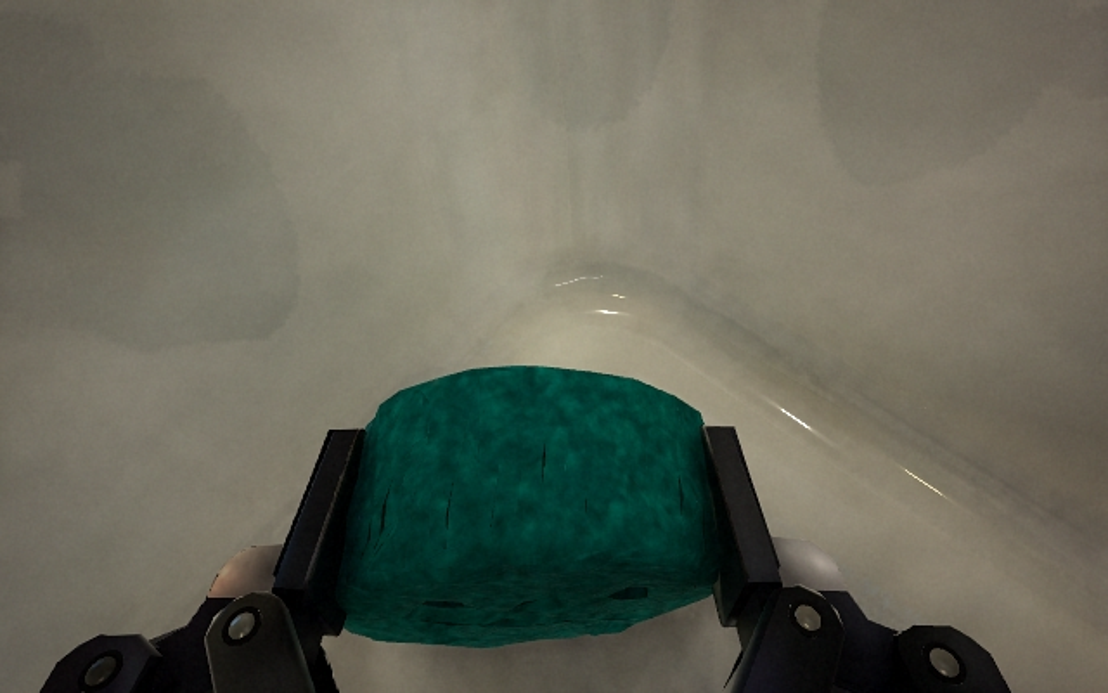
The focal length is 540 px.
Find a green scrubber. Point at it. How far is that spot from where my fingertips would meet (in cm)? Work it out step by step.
Where the fingertips would meet: pixel (536, 420), depth ≈ 13.6 cm
Green scrubber: pixel (572, 508), depth ≈ 9.3 cm
Forward = object depth − fingertip depth = 9.3 − 13.6 = -4.3 cm
Right of the fingertips ≈ 0.7 cm
Down from the fingertips ≈ 0.9 cm
Straight-line distance = √(forward² + right² + down²) = √((-4.3)² + 0.7² + 0.9²) = 4.4 cm
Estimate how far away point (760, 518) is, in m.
0.104
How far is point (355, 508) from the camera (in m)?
0.111
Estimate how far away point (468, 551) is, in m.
0.090
